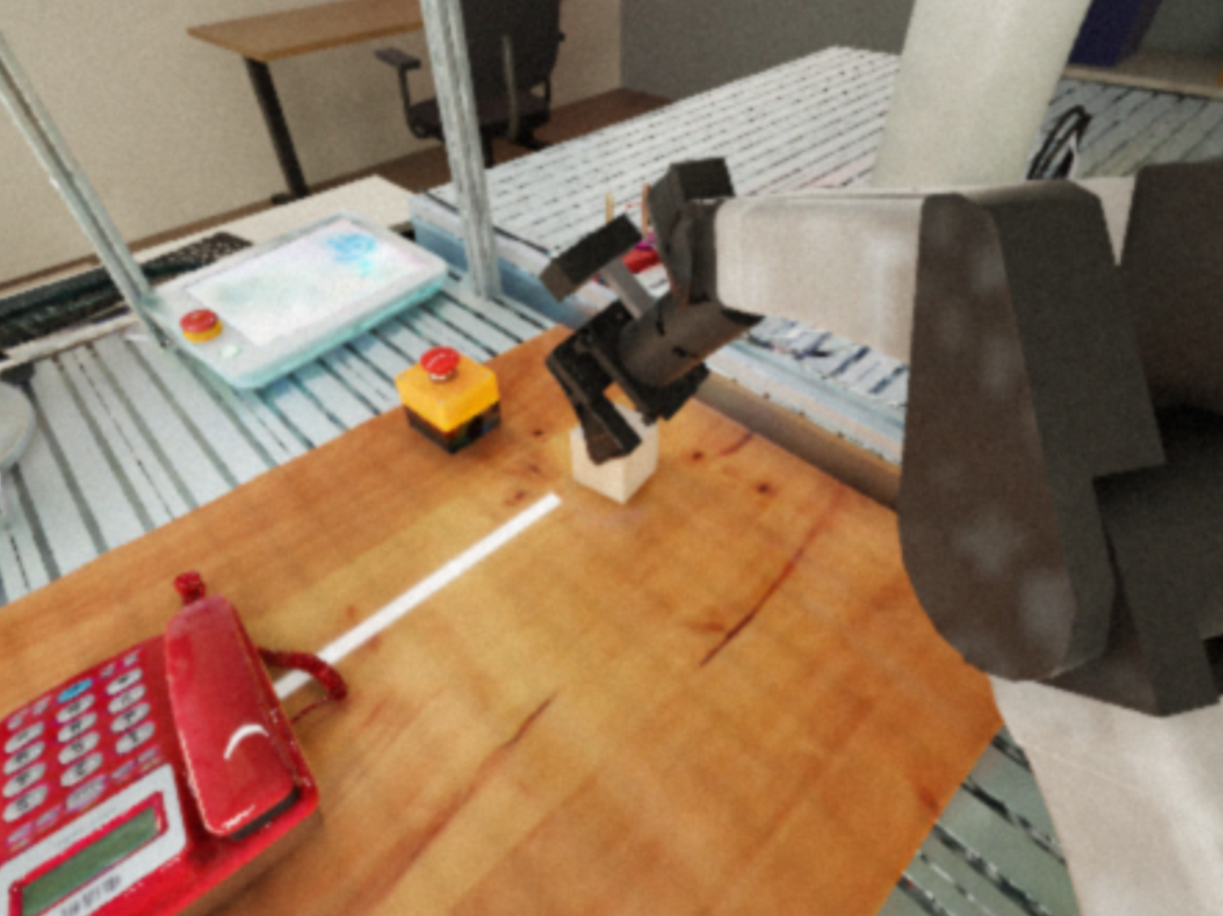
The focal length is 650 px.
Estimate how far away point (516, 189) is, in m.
1.003
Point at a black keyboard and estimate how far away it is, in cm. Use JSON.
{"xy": [78, 311], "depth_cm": 87.5}
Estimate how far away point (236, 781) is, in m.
0.355
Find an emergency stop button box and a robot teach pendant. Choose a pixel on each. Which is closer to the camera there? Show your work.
Emergency stop button box: at (455, 388), depth ~ 63.7 cm
Robot teach pendant: at (286, 316), depth ~ 79.3 cm
Comparison: 63.7 < 79.3
Answer: emergency stop button box
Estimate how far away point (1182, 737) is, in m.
0.142
